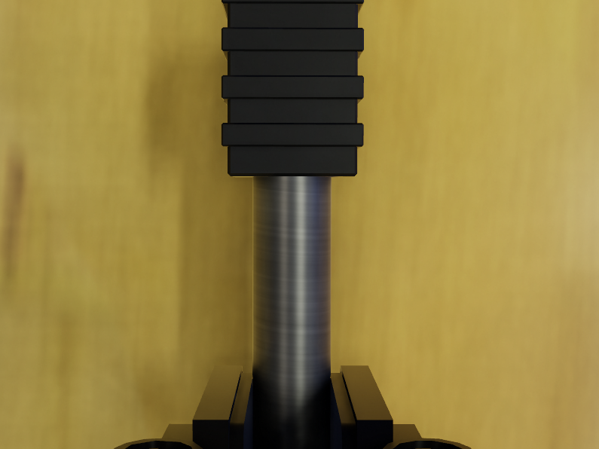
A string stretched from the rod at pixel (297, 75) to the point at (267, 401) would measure 5.6 centimeters.
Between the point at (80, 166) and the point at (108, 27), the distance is 3.1 centimeters.
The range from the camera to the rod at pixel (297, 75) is 14.5 centimeters.
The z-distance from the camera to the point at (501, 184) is 18.8 centimeters.
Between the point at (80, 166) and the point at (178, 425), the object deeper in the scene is the point at (80, 166).
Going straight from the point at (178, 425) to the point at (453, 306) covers 7.1 centimeters.
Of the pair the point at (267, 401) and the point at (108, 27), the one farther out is the point at (108, 27).
